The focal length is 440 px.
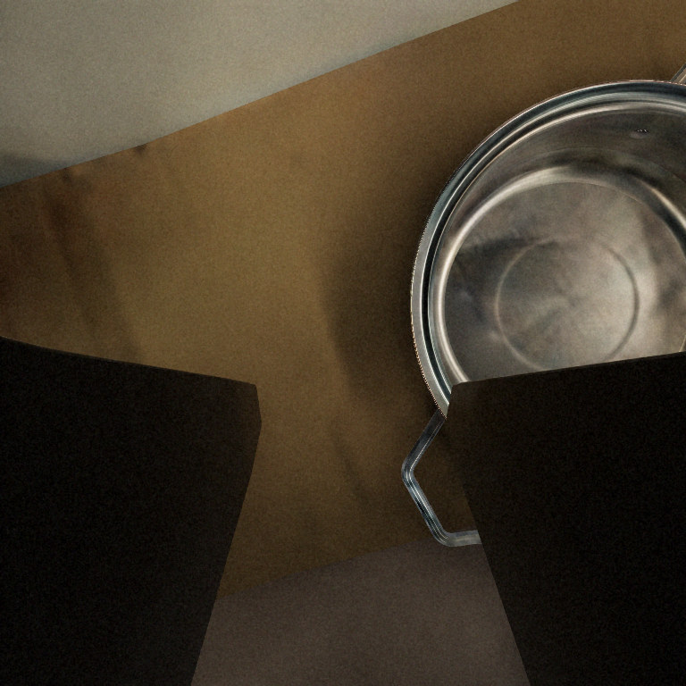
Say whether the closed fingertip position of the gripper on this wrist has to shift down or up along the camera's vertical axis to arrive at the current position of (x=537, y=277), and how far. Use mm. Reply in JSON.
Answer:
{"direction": "up", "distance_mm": 32}

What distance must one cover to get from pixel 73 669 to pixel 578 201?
0.478 ft

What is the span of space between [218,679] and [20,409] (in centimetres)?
11.1

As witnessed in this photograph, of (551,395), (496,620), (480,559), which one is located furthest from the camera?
(480,559)

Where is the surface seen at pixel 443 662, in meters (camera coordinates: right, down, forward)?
(0.021, 0.066, 0.090)

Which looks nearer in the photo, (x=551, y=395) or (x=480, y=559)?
(x=551, y=395)

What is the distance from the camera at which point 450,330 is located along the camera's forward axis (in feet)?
0.43

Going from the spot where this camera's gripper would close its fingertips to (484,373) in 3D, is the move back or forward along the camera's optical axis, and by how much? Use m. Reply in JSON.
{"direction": "forward", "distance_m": 0.039}

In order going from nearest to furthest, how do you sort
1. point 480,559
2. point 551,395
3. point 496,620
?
point 551,395, point 496,620, point 480,559

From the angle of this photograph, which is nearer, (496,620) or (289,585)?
(496,620)

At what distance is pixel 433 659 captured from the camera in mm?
91

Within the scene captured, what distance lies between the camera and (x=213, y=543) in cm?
6.4

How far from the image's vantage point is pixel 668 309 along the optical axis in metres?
0.13

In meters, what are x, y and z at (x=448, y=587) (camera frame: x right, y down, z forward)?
(0.027, 0.063, 0.112)

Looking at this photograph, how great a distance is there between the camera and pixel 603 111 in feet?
0.33

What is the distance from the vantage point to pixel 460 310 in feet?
0.43

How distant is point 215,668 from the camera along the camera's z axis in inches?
4.33

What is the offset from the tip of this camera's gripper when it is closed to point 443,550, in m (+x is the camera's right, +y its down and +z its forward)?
(0.027, 0.049, 0.036)

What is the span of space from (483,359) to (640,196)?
2.56 inches

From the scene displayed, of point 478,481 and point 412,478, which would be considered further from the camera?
point 412,478

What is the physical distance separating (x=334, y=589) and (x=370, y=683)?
37 mm

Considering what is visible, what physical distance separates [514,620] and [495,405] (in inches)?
1.18

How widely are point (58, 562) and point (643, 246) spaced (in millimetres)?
151

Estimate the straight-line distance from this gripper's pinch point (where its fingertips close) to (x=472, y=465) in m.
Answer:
0.03

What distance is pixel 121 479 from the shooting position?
1.52 inches

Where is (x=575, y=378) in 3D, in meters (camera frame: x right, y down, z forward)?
(0.024, 0.004, 0.045)

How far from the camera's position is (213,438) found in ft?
0.20
